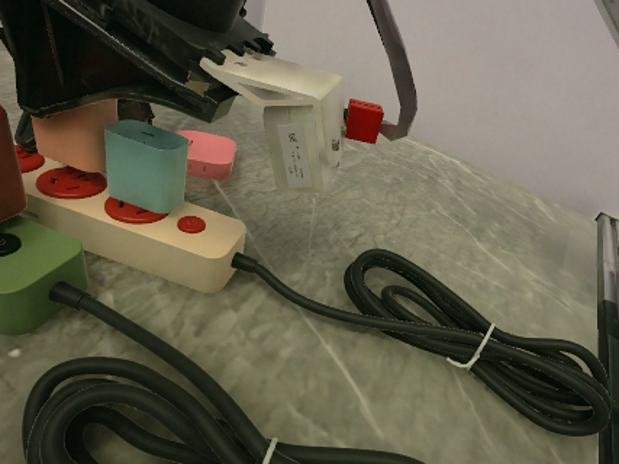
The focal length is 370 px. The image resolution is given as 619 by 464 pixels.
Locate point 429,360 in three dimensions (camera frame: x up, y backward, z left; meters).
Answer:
(-0.080, -0.226, -0.076)

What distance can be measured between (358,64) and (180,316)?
0.635 m

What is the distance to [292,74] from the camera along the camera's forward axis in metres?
0.164

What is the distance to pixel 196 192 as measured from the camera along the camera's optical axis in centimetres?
32.0

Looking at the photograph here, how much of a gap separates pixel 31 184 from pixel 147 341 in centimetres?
13.4

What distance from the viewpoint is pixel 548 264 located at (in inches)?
14.33

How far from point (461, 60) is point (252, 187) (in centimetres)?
45.7

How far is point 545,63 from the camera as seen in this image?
525 mm

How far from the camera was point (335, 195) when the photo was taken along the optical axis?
0.377m

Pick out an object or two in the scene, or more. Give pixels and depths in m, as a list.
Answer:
- light blue plug (139, 145): 0.207 m

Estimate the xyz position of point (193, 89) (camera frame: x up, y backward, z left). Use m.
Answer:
(0.059, -0.155, 0.048)

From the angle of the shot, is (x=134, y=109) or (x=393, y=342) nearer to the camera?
(x=393, y=342)

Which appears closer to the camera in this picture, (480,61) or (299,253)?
(299,253)

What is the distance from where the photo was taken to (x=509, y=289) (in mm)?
311

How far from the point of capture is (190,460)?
14.8 centimetres

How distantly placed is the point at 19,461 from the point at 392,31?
0.201 m

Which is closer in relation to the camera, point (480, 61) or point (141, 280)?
point (141, 280)

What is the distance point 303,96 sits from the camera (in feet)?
0.482
